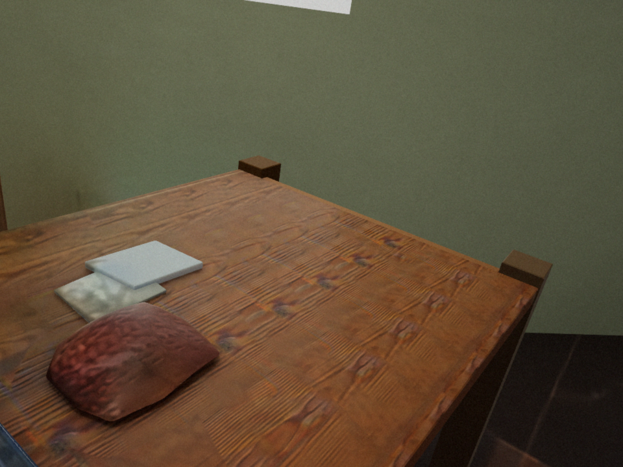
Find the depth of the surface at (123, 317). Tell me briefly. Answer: Roughly 502 millimeters.
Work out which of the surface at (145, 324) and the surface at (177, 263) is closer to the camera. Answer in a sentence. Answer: The surface at (145, 324) is the nearer one.
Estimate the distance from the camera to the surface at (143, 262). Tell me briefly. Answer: About 645 millimeters from the camera.
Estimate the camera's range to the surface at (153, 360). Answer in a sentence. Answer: The camera is 464 millimeters from the surface at (153, 360).
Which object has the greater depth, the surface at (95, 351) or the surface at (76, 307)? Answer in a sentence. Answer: The farther one is the surface at (76, 307).
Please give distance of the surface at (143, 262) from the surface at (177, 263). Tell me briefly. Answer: Close to 44 millimeters.
